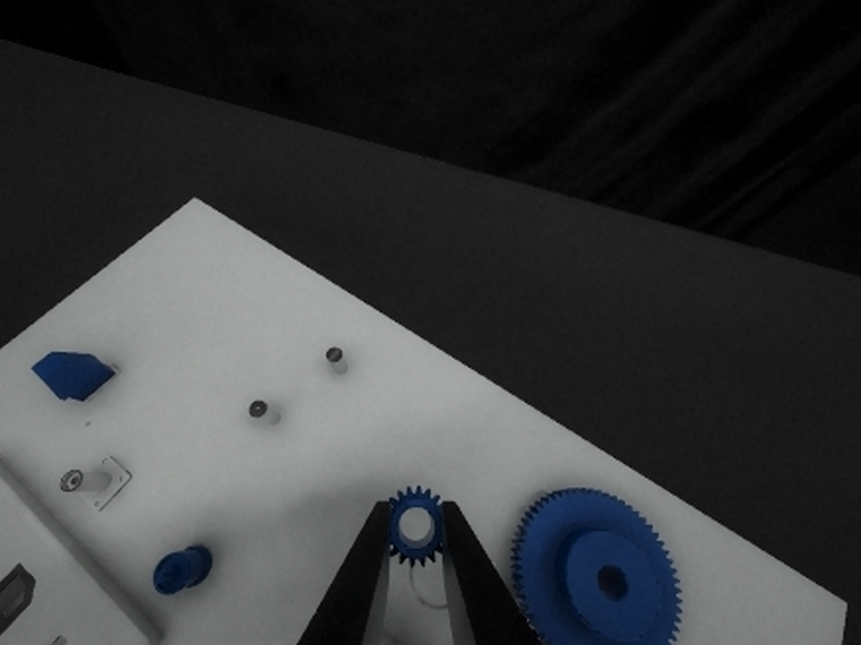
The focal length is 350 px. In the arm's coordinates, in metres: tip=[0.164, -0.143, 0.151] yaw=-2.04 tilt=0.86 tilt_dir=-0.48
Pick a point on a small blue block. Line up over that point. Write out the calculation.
Small blue block: at (91, 372)
Going straight down, the gripper lands at: (410, 507)
Gap right in the image ≈ -0.151 m
Gap up in the image ≈ 0.059 m
Image right, in the arm's axes = (cos(yaw), sin(yaw)) = (cos(-2.04), sin(-2.04)) = (-0.452, -0.892)
Image up, in the arm's axes = (-sin(yaw), cos(yaw)) = (0.892, -0.452)
Move = gap right × image right + gap up × image up = -0.151 × (-0.452, -0.892) + 0.059 × (0.892, -0.452) = (0.121, 0.108) m
New position = tip + move = (0.164, -0.143) + (0.121, 0.108) = (0.285, -0.035) m
Distance to move = √(0.121² + 0.108²) = 0.162 m
Lined up before moving (within 0.02 m)? 0.162 ≥ 0.02, so no
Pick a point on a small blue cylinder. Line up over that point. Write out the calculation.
Small blue cylinder: at (197, 569)
Going straight down, the gripper lands at: (410, 507)
Gap right in the image ≈ -0.083 m
Gap up in the image ≈ -0.021 m
Image right, in the arm's axes = (cos(yaw), sin(yaw)) = (cos(-2.04), sin(-2.04)) = (-0.452, -0.892)
Image up, in the arm's axes = (-sin(yaw), cos(yaw)) = (0.892, -0.452)
Move = gap right × image right + gap up × image up = -0.083 × (-0.452, -0.892) + (-0.021) × (0.892, -0.452) = (0.019, 0.084) m
New position = tip + move = (0.164, -0.143) + (0.019, 0.084) = (0.183, -0.059) m
Distance to move = √(0.019² + 0.084²) = 0.086 m
Lined up before moving (within 0.02 m)? 0.086 ≥ 0.02, so no
